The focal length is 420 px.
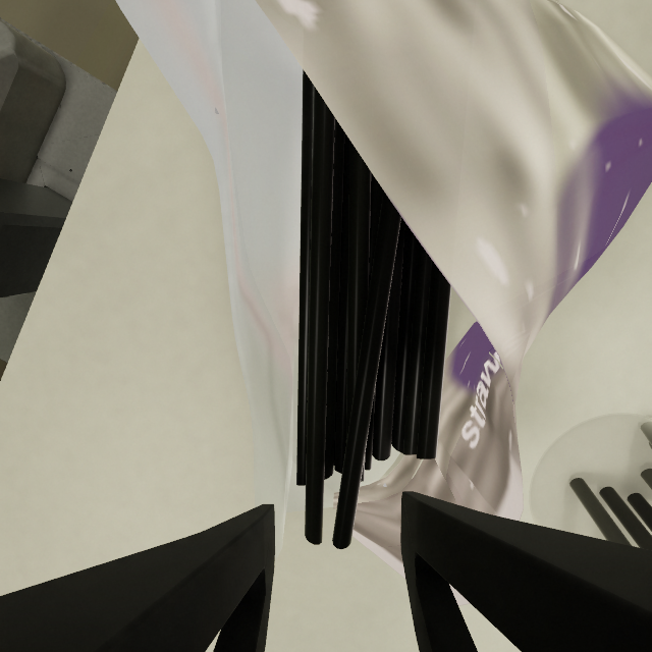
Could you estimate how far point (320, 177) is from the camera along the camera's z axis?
0.165m

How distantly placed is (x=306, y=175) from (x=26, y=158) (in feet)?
2.279

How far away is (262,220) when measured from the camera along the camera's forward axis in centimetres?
21.0

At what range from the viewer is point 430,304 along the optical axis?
0.172 metres

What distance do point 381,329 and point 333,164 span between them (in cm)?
7.0

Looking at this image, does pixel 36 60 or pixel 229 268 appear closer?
pixel 229 268

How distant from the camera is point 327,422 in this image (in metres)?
0.192

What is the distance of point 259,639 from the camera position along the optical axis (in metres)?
0.075

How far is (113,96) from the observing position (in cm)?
65.3

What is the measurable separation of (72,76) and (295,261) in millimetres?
667

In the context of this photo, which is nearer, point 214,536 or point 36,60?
point 214,536

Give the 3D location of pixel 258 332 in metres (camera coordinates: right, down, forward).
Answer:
(-0.034, 0.003, 0.211)

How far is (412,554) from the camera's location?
0.083m

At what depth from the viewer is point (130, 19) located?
0.322 feet

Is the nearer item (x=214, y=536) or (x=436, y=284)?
(x=214, y=536)

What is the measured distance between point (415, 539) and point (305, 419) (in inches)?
4.51

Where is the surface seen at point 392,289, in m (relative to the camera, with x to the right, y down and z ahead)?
(0.029, -0.016, 0.180)
